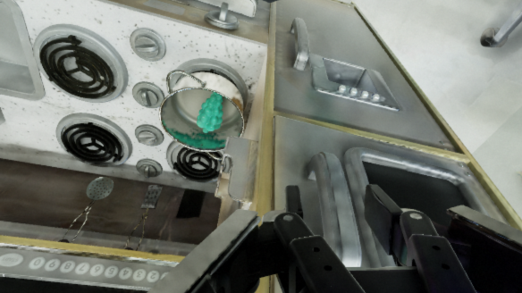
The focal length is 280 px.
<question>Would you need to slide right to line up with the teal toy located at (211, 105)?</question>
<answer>No</answer>
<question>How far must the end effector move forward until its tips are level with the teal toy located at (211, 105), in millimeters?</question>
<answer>302 millimeters</answer>
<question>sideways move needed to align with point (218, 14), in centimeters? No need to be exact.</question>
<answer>13 centimeters to the left</answer>
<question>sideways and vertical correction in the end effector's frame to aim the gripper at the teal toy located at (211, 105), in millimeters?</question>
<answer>137 millimeters to the left, 23 millimeters up</answer>
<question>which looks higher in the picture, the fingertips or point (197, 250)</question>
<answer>The fingertips</answer>
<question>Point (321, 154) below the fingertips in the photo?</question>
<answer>No</answer>
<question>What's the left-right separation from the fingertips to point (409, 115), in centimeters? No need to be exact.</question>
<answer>17 centimeters to the right</answer>
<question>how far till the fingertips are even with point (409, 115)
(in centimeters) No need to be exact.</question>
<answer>25 centimeters</answer>
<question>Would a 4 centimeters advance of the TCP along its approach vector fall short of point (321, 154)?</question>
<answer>Yes</answer>
